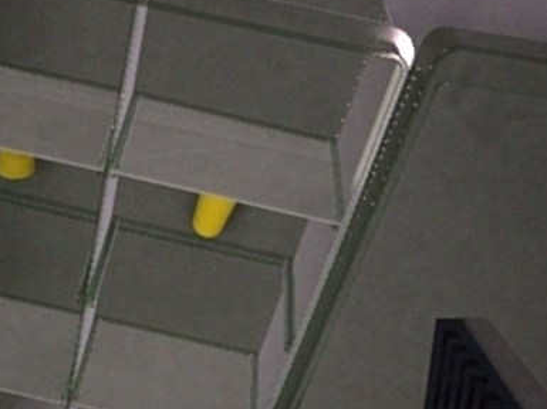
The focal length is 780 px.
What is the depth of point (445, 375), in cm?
12.3
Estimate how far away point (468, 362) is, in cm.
11.7
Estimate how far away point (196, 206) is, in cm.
25.0
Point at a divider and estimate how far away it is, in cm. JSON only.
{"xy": [137, 382], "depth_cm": 27.1}
